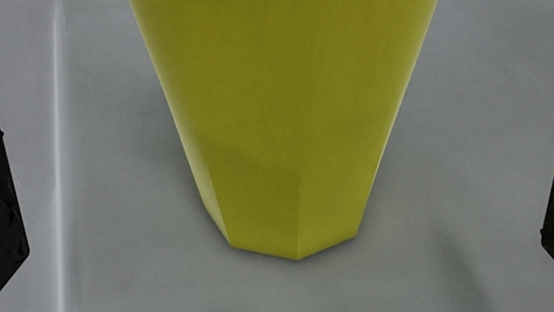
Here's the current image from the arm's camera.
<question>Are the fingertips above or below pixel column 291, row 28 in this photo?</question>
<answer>The fingertips appear below pixel column 291, row 28 in the photo.</answer>
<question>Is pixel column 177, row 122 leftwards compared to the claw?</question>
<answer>yes</answer>
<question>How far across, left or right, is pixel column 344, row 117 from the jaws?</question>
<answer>My estimate is 11 mm right.</answer>
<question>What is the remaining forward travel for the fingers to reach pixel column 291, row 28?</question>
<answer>7 mm.</answer>
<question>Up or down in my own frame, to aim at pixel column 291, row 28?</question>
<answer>Up, in its own frame.</answer>
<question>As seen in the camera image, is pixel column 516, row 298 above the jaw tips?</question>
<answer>No.</answer>
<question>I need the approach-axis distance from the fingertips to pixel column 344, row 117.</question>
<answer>17 mm ahead.</answer>
